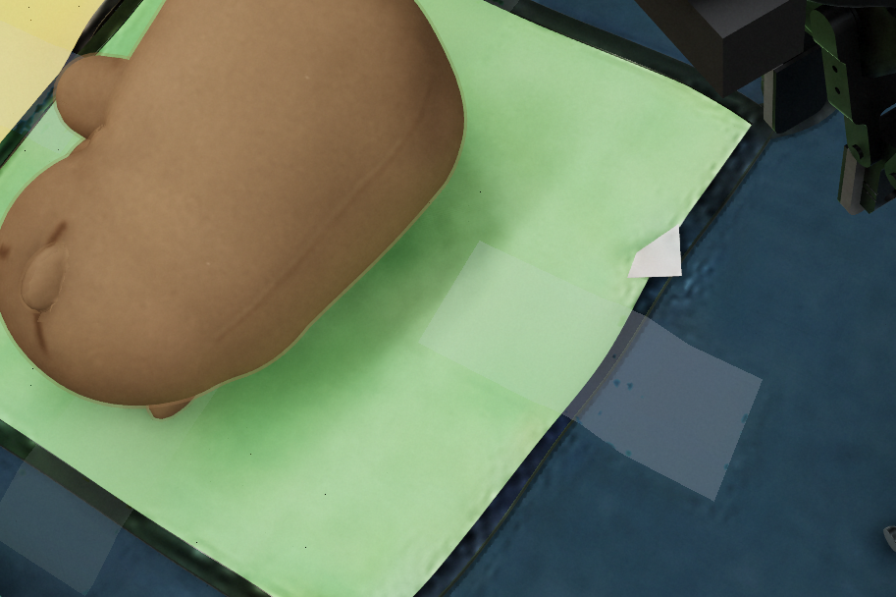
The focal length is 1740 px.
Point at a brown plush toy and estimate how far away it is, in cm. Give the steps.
Location: (119, 256)
Opposite edges: (95, 52), (340, 297)
Size in pixels = sqrt((340 - 95)^2 + (297 - 52)^2) = 346 px
Real size ≈ 13.9 cm
Distance = focal length * real size / size in pixels = 1740 * 13.9 / 346 = 69.9 cm
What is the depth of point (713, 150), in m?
0.743
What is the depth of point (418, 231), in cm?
74.6
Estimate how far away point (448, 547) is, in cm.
67.1
